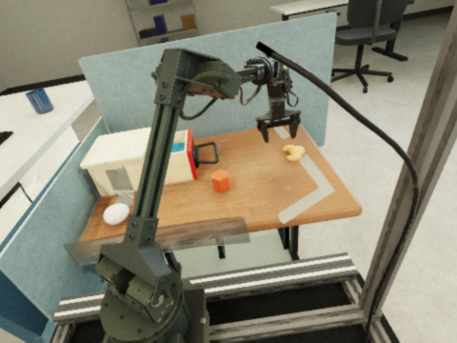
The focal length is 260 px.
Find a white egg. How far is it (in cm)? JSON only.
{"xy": [112, 215], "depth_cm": 55.6}
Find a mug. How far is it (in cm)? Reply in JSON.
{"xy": [42, 100], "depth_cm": 116.9}
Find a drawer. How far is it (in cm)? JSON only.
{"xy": [182, 164], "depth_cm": 63.7}
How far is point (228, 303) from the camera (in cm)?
44.1
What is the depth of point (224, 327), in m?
0.38
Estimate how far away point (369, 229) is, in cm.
126.4
